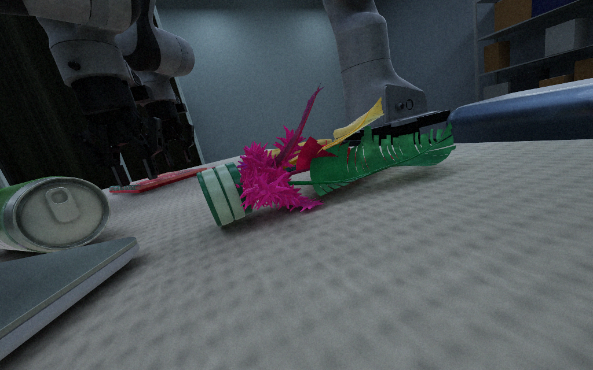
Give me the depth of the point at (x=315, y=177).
The camera is 0.158 metres from the point at (x=315, y=177).

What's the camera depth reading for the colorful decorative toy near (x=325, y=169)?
Maybe 0.160 metres.

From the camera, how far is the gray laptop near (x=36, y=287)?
About 0.091 metres.

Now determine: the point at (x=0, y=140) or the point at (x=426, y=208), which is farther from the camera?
The point at (x=0, y=140) is farther.

